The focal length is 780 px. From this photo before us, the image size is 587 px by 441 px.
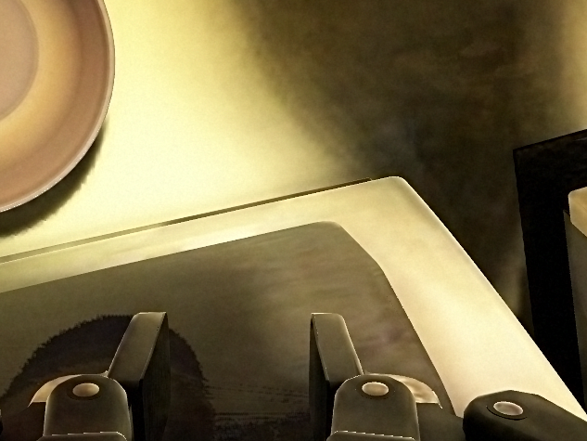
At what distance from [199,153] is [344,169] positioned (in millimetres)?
72

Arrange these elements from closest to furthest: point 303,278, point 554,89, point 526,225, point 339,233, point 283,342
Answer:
1. point 283,342
2. point 303,278
3. point 339,233
4. point 554,89
5. point 526,225

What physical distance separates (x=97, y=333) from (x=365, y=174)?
0.172m

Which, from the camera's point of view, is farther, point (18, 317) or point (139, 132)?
point (139, 132)

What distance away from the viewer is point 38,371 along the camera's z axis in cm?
25.0

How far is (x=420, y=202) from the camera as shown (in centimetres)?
32.5

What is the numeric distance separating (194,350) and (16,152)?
124 mm

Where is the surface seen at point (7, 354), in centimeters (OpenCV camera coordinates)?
(-9.8, 4.6, 26.5)

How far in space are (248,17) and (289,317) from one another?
0.155m

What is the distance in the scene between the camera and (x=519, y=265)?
42.5 cm

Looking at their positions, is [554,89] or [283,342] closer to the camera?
[283,342]

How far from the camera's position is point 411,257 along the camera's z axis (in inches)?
10.97

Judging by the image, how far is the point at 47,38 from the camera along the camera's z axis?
30.8cm

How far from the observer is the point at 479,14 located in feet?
1.193

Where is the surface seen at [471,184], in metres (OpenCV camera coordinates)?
(0.090, -0.018, 0.400)

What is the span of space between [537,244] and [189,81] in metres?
0.202

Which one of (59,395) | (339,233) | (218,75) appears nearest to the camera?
(59,395)

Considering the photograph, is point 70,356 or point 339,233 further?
point 339,233

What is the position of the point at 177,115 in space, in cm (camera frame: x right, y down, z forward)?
(-5.4, -4.9, 36.2)

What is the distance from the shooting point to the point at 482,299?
0.809ft

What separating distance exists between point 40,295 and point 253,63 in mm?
141

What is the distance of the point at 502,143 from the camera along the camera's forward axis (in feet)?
1.289

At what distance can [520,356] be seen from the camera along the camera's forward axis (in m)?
0.219
